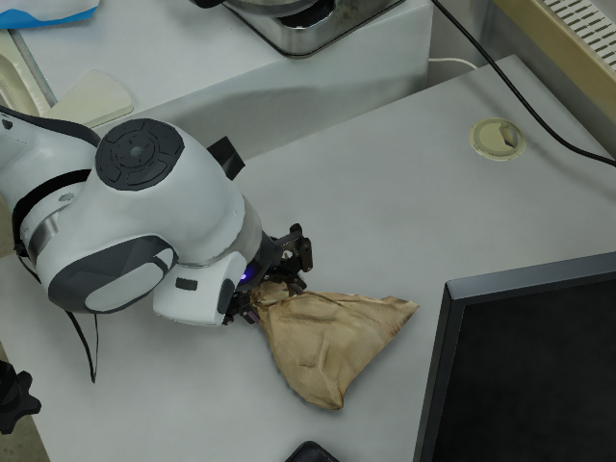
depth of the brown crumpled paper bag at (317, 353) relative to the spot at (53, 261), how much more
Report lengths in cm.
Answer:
21.2 cm.
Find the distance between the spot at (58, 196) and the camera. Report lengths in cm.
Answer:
83.5 cm.
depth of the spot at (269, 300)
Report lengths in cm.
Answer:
108.2 cm.
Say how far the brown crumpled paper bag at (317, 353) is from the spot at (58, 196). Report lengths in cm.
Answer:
32.7 cm.
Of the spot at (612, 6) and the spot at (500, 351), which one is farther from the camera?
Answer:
The spot at (612, 6).
